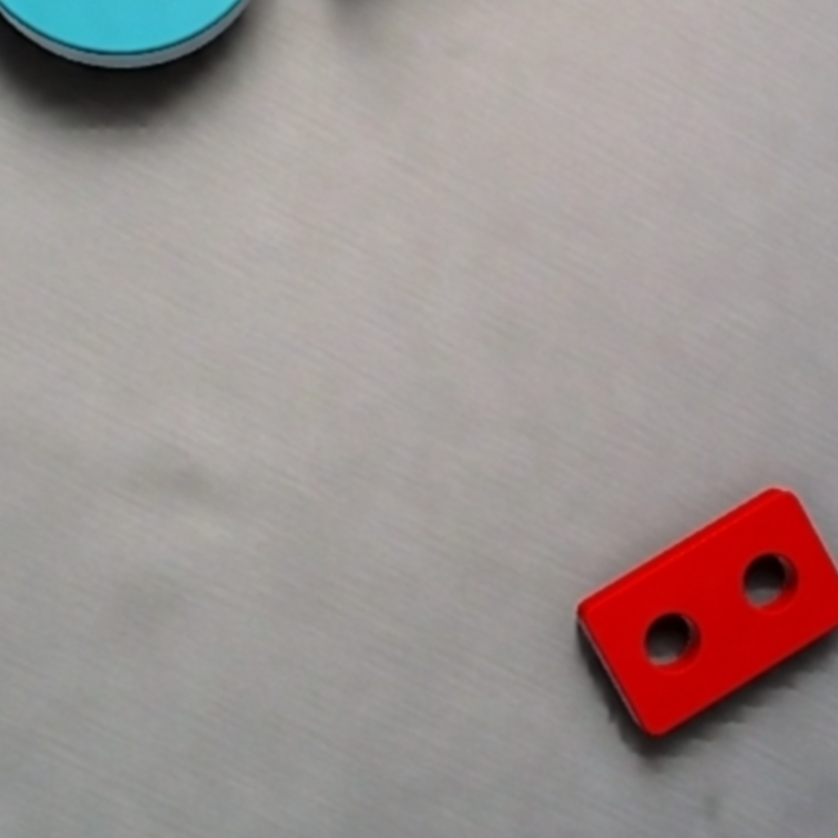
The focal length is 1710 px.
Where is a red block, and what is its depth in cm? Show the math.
Pixel: (739, 638)
Edges: (609, 675), (823, 546)
Span in the image = √((823 - 609)² + (675 - 546)²) = 250 px
Actual span ≈ 4.3 cm
Distance = focal length × actual span / span in the image = 1710 × 4.3 / 250 = 29.4 cm
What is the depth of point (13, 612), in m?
0.283
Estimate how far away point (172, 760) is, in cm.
28.7
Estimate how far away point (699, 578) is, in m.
0.292
